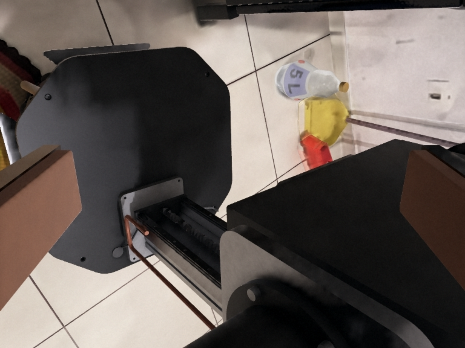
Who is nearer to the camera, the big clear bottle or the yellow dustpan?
the big clear bottle
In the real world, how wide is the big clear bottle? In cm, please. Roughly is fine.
13cm
